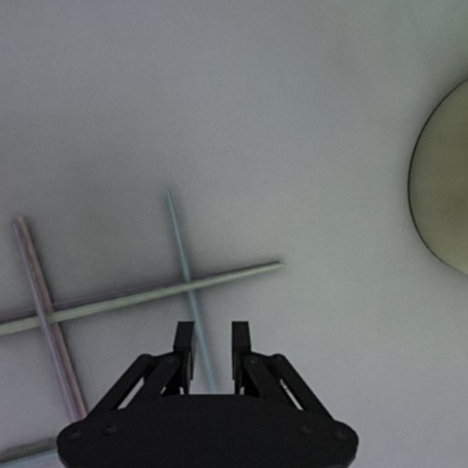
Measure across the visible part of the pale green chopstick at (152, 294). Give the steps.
Actual size ≈ 17.1 cm
Edges: (47, 318), (285, 264)
Size in pixels = √((285 - 47)² + (318 - 264)²) = 244 px
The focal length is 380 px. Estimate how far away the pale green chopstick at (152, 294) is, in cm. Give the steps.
Distance = focal length × actual size / size in pixels = 380 × 17.1 / 244 = 26.6 cm
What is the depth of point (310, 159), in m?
0.279
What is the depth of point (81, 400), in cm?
28.6
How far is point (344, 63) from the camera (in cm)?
26.7
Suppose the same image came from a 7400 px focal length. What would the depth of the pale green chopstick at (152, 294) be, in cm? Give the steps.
Distance = focal length × actual size / size in pixels = 7400 × 17.1 / 244 = 518.6 cm
